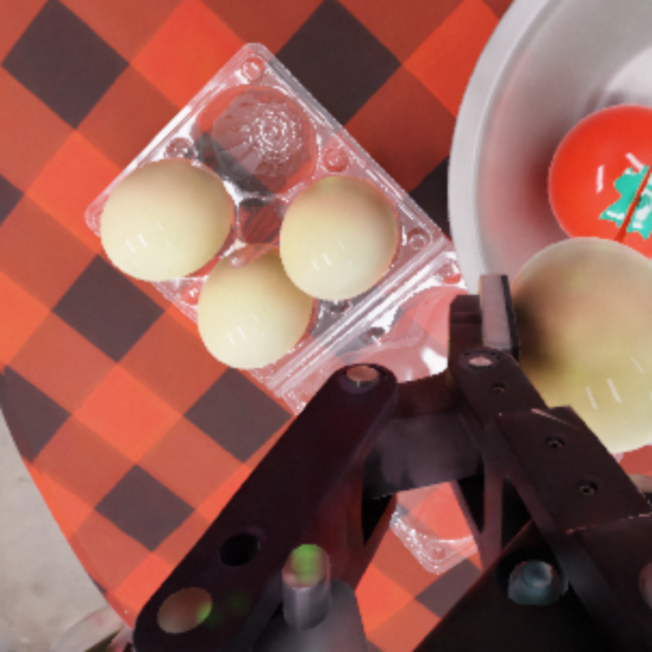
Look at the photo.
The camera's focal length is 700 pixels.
(1) Give me the range from the camera to the egg at [175, 209].
Solution: 259 mm
(2) How far is point [601, 231] from where the picture was taken?
Solution: 247 mm
(3) Point [186, 31] vs point [607, 140]: how much deeper into the scene is the first?
Solution: 51 mm
(4) So which is further, point [418, 459] or point [48, 605]?
Solution: point [48, 605]
(5) distance camera point [203, 306]
Solution: 277 mm
